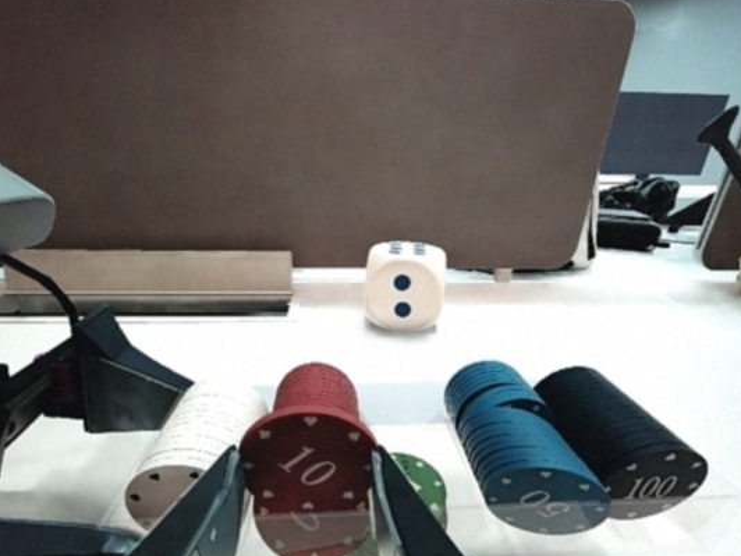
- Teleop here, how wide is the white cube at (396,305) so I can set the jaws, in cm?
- 8.0 cm
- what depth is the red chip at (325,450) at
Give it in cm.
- 10.0 cm
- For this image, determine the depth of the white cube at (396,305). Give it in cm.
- 39.9 cm
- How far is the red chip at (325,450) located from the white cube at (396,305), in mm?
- 309 mm
